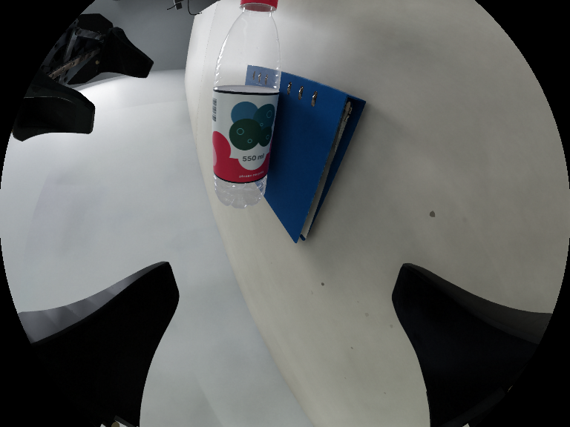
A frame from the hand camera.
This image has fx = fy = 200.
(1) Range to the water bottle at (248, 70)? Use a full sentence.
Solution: The estimated depth of the water bottle at (248, 70) from the camera is 4.8 inches.
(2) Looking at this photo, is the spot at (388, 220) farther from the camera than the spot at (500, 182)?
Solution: yes
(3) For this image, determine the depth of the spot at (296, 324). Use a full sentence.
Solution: From where the picture was taken, the spot at (296, 324) is about 10.8 inches away.
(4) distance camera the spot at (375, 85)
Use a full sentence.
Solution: The spot at (375, 85) appears at a camera distance of 4.1 inches.
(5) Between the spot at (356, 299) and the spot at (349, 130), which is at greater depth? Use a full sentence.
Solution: Looking at the spot at (356, 299) and the spot at (349, 130), the one further back is the spot at (356, 299).
